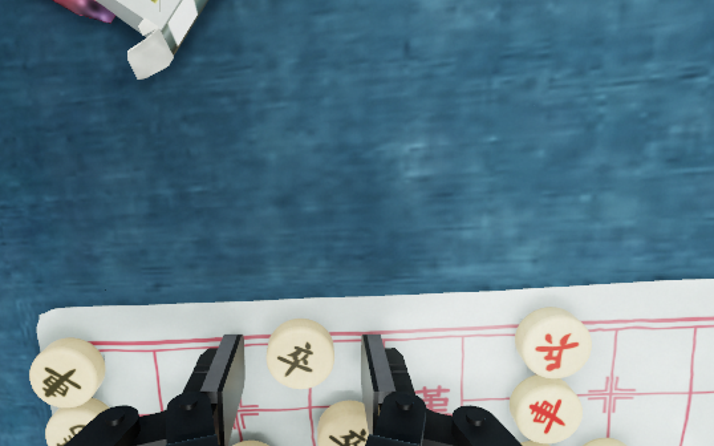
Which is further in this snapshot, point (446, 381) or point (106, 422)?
point (446, 381)

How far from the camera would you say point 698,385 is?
0.206m

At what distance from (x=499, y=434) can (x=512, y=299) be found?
0.068m

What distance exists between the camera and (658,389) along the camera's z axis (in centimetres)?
20.6

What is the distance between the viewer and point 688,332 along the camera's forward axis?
0.200 metres

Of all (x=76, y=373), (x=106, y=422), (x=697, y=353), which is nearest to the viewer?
(x=106, y=422)

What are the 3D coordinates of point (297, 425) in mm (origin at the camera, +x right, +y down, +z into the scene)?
(-24, 81, 200)

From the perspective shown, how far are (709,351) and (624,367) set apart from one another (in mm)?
32

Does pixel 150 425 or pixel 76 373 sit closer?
pixel 150 425

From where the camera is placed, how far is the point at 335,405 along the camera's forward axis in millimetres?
196

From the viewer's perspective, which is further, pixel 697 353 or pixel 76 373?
pixel 697 353

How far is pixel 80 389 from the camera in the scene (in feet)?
0.584

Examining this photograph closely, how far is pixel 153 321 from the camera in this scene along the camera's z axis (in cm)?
18.3

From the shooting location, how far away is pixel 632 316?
196 millimetres

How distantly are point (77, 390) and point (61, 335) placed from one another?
0.022 meters

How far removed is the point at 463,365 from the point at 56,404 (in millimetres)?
156

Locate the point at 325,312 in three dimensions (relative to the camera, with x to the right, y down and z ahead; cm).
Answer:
(-1.2, 3.4, 18.7)

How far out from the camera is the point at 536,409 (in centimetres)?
19.4

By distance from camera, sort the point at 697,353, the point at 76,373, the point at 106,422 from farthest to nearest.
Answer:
1. the point at 697,353
2. the point at 76,373
3. the point at 106,422

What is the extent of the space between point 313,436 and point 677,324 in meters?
0.147

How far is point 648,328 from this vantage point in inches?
7.80

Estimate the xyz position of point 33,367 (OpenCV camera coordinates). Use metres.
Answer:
(-0.119, 0.053, 0.174)

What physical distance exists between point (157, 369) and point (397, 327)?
95 mm
